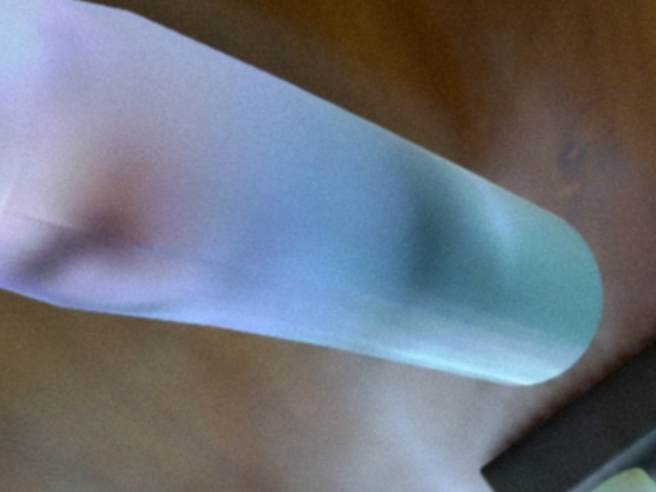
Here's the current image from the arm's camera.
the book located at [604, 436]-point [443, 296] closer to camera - Point [443, 296]
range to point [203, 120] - 91 millimeters
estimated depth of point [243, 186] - 95 millimeters
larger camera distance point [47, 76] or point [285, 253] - Point [285, 253]
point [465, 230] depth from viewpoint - 126 millimeters
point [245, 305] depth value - 106 millimeters
